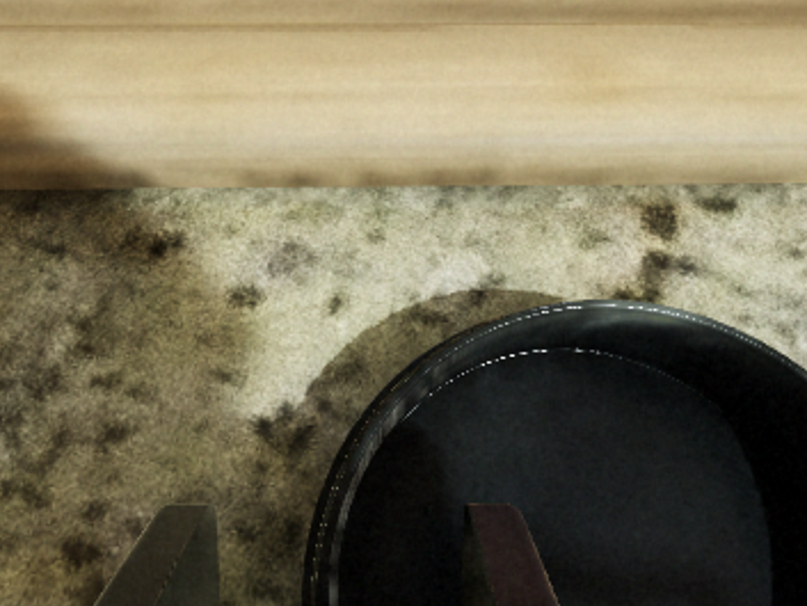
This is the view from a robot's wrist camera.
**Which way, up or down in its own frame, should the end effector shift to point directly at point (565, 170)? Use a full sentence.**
For pointing at point (565, 170), the required vertical shift in the gripper's frame is up.

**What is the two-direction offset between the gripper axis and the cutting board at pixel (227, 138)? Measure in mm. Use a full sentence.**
The in-plane displacement from the gripper axis to the cutting board at pixel (227, 138) amounts to 25 mm left and 60 mm up.

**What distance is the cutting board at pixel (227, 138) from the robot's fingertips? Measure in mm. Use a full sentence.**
The cutting board at pixel (227, 138) lies roughly 83 mm from the fingertips.

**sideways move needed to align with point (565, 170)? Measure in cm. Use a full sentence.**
Measured left/right from the fingertips, point (565, 170) sits 4.4 cm right.

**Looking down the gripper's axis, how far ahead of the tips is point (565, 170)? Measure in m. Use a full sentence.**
In the pointing direction, the distance still to close between the jaws and point (565, 170) is 0.059 m.

